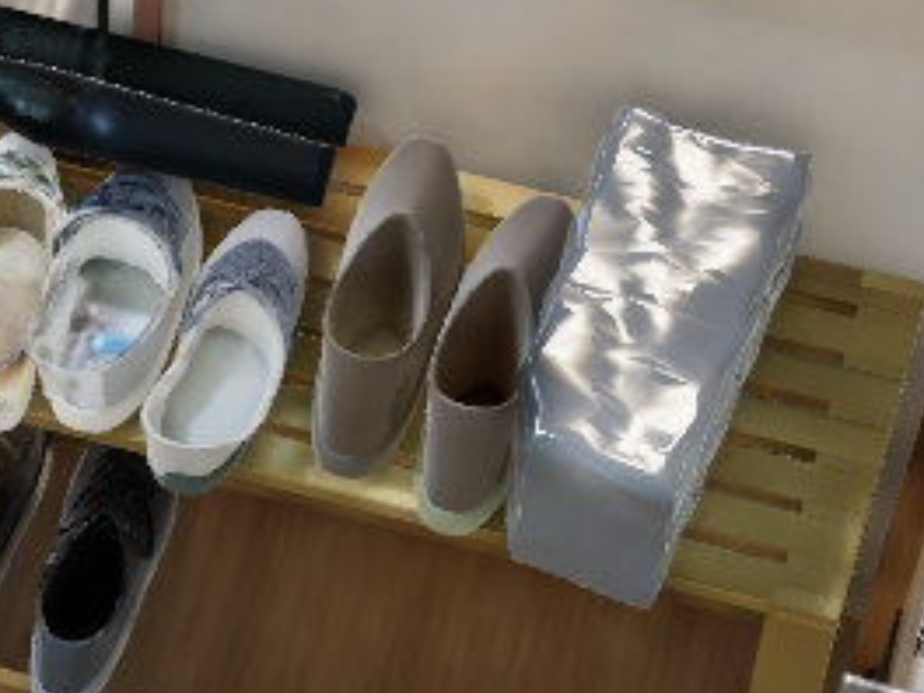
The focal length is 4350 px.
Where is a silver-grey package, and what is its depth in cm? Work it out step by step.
Position in the image: (586, 477)
Edge pixels: (563, 577), (720, 137)
Apparent size = √((720 − 563)² + (577 − 137)²) = 467 px
Real size ≈ 29.9 cm
Distance from the camera = focal length × real size / apparent size = 4350 × 29.9 / 467 = 278.5 cm
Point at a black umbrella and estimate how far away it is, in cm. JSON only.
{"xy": [166, 127], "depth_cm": 288.1}
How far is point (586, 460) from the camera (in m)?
2.65
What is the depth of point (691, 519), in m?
2.80
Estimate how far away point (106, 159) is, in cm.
289.5
